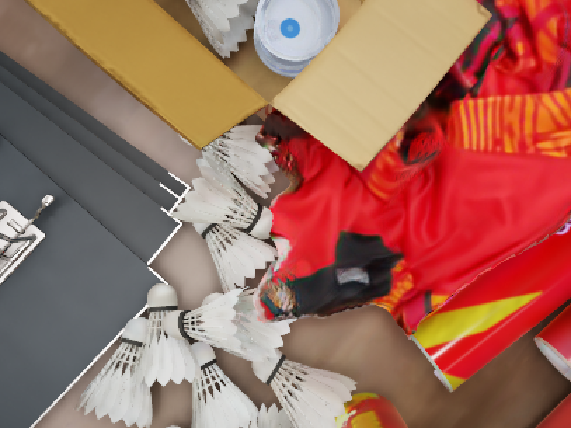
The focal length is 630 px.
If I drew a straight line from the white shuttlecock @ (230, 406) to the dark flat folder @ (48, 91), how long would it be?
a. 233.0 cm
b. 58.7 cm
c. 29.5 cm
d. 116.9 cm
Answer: c. 29.5 cm
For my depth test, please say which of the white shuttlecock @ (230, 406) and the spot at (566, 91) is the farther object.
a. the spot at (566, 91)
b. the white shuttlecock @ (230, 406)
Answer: b. the white shuttlecock @ (230, 406)
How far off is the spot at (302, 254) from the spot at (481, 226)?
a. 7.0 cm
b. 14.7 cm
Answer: b. 14.7 cm
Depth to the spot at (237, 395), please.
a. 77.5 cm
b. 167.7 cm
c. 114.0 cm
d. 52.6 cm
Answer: d. 52.6 cm
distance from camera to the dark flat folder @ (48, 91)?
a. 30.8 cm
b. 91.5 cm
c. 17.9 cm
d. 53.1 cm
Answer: d. 53.1 cm
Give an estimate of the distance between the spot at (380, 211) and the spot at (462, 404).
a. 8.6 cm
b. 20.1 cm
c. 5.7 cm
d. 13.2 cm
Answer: b. 20.1 cm
